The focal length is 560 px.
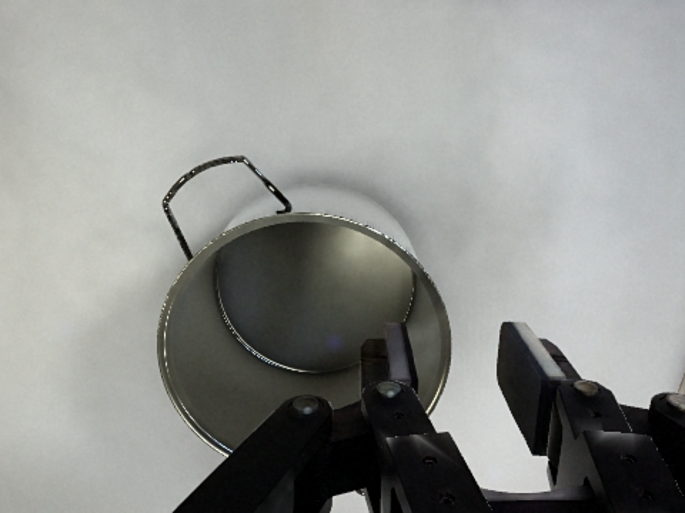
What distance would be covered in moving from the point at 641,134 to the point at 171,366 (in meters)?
0.20

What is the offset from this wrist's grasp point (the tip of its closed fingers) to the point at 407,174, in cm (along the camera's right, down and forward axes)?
(-0.6, -6.3, 6.2)

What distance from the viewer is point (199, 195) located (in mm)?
237

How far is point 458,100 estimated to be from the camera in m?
0.23

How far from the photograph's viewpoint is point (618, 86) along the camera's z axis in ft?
0.73

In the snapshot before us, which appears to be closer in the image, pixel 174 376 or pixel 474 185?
pixel 174 376

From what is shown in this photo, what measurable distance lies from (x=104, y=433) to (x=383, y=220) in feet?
0.56

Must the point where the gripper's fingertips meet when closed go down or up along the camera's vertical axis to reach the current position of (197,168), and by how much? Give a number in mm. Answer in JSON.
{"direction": "up", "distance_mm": 55}

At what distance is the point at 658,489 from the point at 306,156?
177mm

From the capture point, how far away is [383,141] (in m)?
0.23

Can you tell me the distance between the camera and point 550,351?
15.3cm

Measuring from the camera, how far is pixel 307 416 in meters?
0.12

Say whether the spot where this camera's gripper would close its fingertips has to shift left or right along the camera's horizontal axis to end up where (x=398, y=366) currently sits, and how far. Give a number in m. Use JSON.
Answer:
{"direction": "left", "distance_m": 0.019}

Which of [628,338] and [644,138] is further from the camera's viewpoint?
[628,338]

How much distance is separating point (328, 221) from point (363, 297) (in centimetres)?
8.4

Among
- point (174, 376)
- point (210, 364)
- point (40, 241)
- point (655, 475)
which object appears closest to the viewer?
point (655, 475)

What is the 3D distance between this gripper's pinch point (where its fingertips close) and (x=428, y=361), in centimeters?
3.1

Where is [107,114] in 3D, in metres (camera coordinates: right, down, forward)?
(-0.092, -0.056, 0.227)

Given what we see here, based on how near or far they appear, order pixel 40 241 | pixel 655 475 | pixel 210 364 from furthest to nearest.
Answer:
pixel 40 241
pixel 210 364
pixel 655 475

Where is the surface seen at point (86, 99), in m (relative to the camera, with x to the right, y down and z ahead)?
(-0.100, -0.062, 0.226)

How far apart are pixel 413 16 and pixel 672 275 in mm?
162

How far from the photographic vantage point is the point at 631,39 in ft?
0.71

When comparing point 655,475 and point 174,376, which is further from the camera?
point 174,376

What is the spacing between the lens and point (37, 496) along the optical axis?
28.1 cm

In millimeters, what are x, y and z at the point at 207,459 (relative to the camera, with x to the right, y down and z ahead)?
(-65, 98, 275)

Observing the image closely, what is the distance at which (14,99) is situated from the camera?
226 mm
